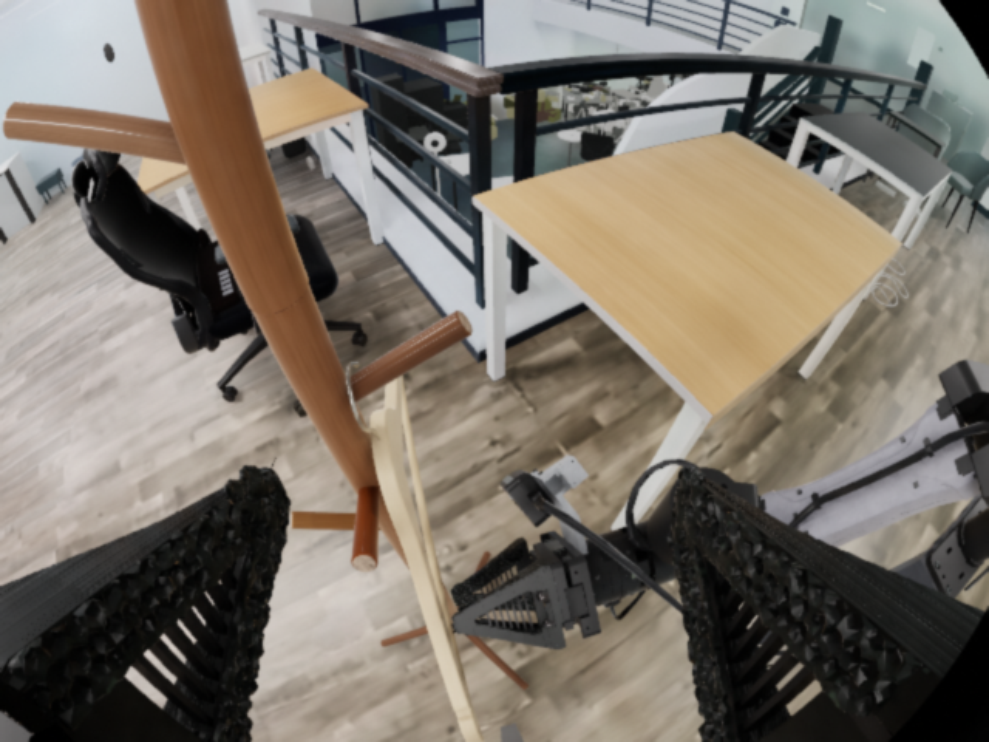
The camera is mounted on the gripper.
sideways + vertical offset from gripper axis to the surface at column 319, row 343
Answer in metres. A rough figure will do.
0.09 to the left and 0.03 down
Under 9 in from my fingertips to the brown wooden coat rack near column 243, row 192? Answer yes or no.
Yes
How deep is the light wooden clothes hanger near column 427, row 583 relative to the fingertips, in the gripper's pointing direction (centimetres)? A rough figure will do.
13
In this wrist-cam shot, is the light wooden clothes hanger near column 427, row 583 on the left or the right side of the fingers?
left
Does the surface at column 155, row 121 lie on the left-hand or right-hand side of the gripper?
left
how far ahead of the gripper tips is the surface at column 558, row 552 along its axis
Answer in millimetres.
146
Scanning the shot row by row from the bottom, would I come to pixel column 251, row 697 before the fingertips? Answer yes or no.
Yes
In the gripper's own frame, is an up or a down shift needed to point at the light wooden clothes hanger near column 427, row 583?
down
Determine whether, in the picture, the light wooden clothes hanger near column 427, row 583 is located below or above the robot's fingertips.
Below
